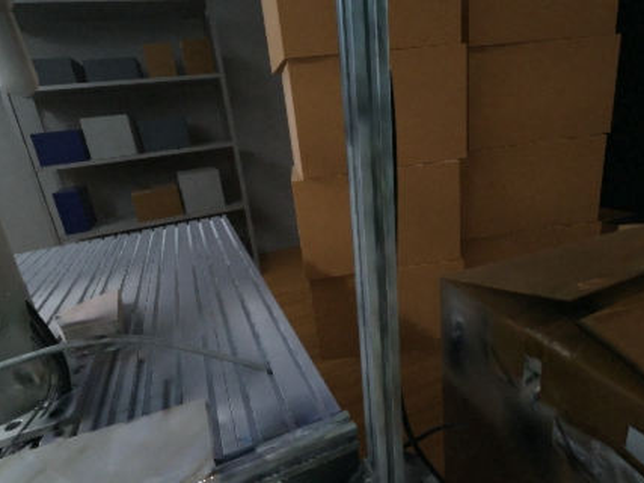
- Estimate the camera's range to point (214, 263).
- Around 997mm.
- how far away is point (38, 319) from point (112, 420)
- Just about 165mm.
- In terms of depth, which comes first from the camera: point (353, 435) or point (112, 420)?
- It's point (353, 435).
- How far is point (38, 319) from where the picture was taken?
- Approximately 525mm.
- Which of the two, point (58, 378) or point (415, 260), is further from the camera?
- Point (415, 260), it's more distant.
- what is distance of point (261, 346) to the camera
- About 627mm from the camera.
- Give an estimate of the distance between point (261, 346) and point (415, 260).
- approx 1206mm
